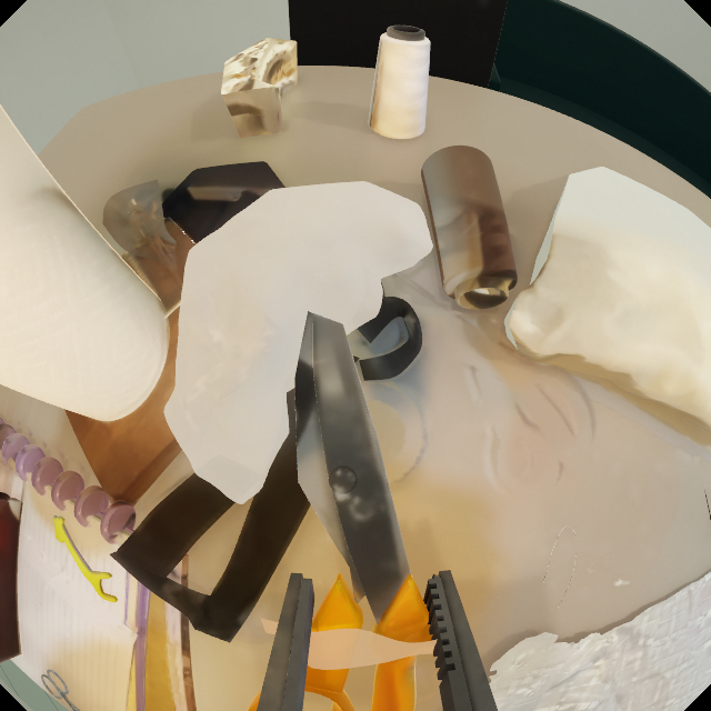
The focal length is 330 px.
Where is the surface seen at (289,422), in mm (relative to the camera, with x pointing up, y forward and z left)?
(-38, 184, 37)

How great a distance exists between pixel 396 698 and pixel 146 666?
19.3 cm

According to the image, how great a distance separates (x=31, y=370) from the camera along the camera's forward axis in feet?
0.30

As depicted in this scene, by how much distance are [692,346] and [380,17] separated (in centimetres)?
66.2

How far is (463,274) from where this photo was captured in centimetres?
17.8

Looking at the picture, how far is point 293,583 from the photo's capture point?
0.08m

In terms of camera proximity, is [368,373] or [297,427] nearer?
[297,427]

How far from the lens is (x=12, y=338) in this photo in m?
0.08

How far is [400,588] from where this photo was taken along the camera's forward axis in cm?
8.1

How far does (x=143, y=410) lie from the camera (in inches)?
6.79

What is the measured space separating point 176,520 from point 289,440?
8.6 cm

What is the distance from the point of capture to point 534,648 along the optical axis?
0.13 m

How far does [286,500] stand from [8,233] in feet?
0.59

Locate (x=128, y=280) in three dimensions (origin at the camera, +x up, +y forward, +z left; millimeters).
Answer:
(40, 145, 120)

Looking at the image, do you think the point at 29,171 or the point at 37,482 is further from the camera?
the point at 37,482

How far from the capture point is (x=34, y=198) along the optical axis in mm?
71

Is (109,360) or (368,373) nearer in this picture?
(109,360)
